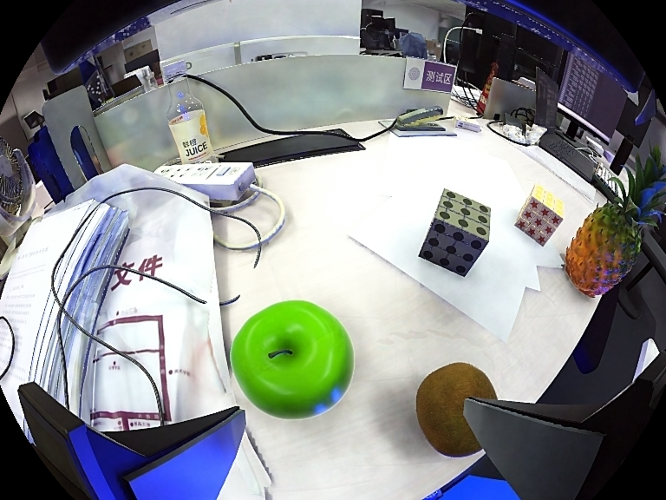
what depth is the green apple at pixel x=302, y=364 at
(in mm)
122
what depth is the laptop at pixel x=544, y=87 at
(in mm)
485
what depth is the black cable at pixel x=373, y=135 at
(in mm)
457
